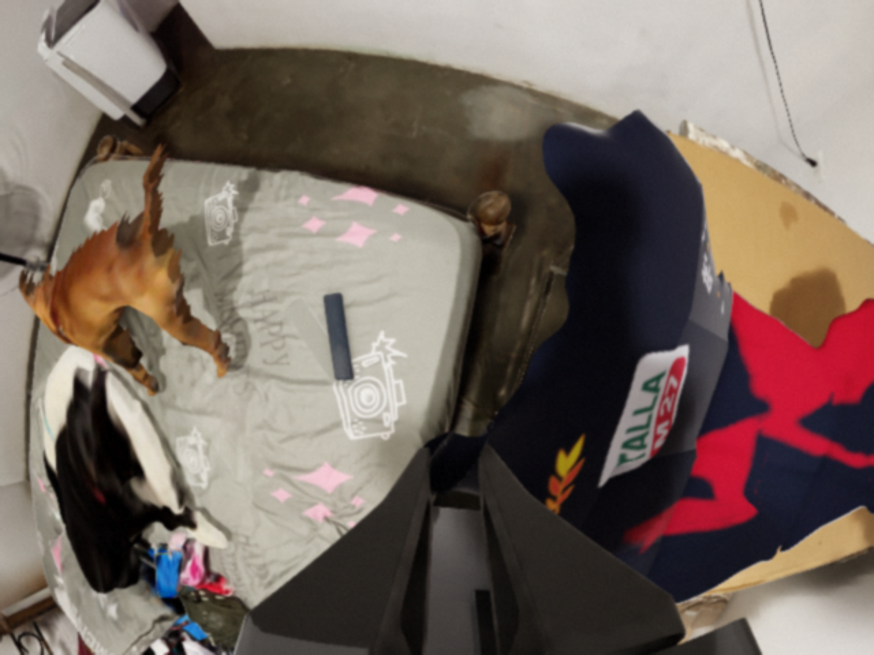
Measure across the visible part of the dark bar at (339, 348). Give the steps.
Real size ~ 16.5 cm
Endpoints: (332, 293), (344, 380)
Apparent size = sqrt((344 - 332)**2 + (380 - 293)**2) = 88 px
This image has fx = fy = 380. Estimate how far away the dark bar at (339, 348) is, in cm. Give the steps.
Depth = focal length * real size / apparent size = 380 * 16.5 / 88 = 71.2 cm
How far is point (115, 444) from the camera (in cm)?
62.8
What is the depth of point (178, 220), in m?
0.737
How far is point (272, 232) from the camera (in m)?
0.711
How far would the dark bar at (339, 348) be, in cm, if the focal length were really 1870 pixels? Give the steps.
Depth = focal length * real size / apparent size = 1870 * 16.5 / 88 = 350.6 cm
